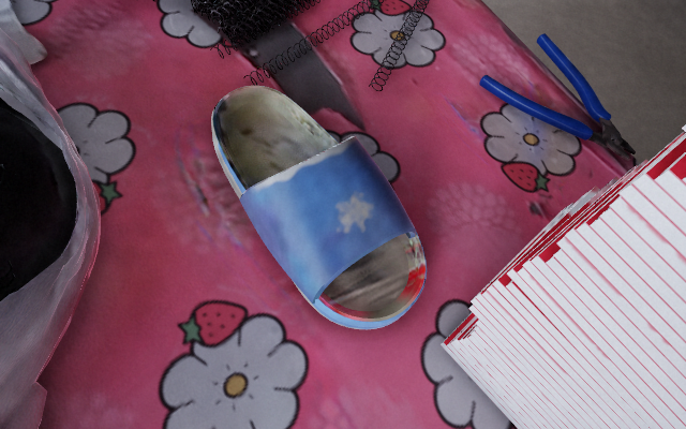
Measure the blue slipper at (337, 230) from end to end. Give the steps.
Real size ≈ 17.9 cm
Endpoints: (242, 87), (397, 319)
Size in the image = √((397 - 242)² + (319 - 87)²) = 279 px
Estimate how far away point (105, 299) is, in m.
0.265
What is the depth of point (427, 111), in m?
0.368
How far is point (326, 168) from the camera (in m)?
0.261
